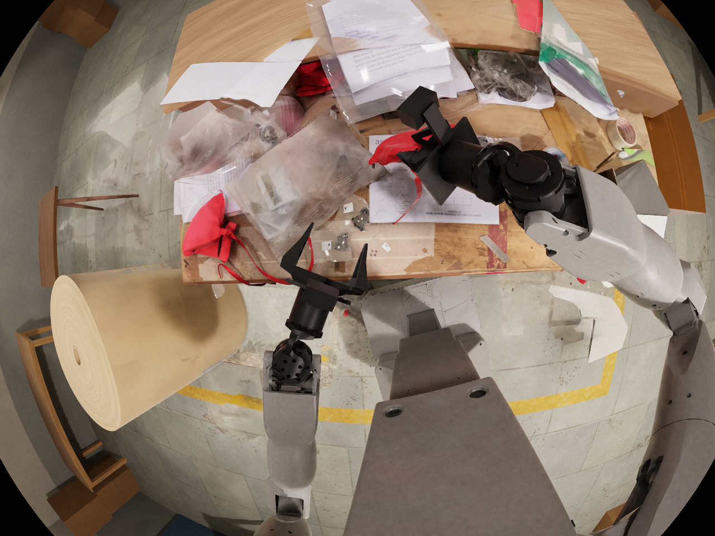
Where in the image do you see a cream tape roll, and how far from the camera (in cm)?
(624, 127), 46.4 cm

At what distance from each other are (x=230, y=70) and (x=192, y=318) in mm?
1053

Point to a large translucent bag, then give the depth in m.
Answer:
[223, 138], 0.510 m

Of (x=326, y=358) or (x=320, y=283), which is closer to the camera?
(x=320, y=283)

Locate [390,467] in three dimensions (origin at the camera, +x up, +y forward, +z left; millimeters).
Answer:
(-208, 239, -34)

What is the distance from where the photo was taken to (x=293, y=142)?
23.48 inches

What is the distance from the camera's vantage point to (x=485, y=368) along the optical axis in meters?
1.025

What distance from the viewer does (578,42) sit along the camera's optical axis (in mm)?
343

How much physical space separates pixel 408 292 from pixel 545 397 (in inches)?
46.39

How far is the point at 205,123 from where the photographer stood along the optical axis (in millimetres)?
476

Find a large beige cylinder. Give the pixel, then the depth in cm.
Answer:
(138, 319), 83.0 cm

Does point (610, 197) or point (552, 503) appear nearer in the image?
point (552, 503)

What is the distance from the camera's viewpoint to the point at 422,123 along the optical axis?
0.866 ft

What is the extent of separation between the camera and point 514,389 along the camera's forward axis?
4.435 ft

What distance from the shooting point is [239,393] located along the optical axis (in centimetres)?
165.2

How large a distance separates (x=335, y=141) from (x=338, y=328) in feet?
3.634

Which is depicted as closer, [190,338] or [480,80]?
[480,80]

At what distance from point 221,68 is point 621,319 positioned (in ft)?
7.290

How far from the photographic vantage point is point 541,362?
1312 mm

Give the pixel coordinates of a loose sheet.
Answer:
(208, 76)

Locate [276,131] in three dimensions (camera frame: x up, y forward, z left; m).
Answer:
(0.343, 0.625, 0.203)
